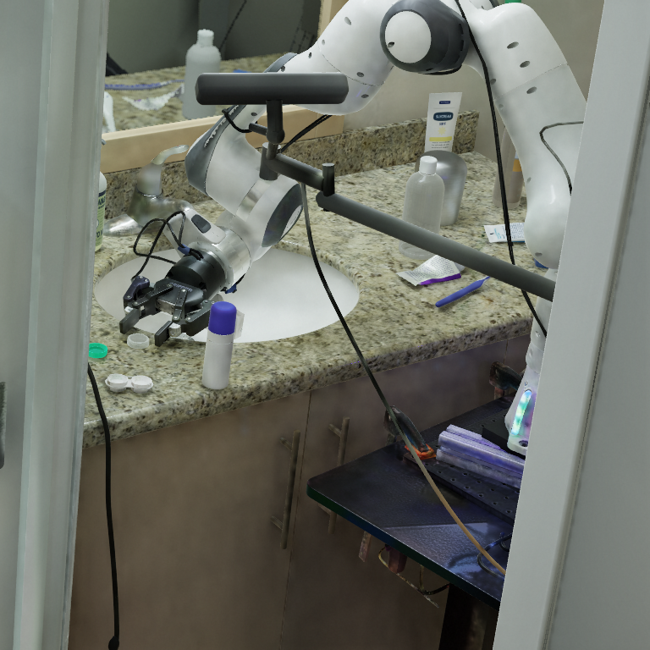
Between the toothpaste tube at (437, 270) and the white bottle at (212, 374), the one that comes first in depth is the white bottle.
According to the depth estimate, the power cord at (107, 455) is 2.59 meters from the camera.
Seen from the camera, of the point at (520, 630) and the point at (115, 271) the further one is the point at (115, 271).
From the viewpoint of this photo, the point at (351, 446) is 2.96 meters away.
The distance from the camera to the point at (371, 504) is 2.71 meters.
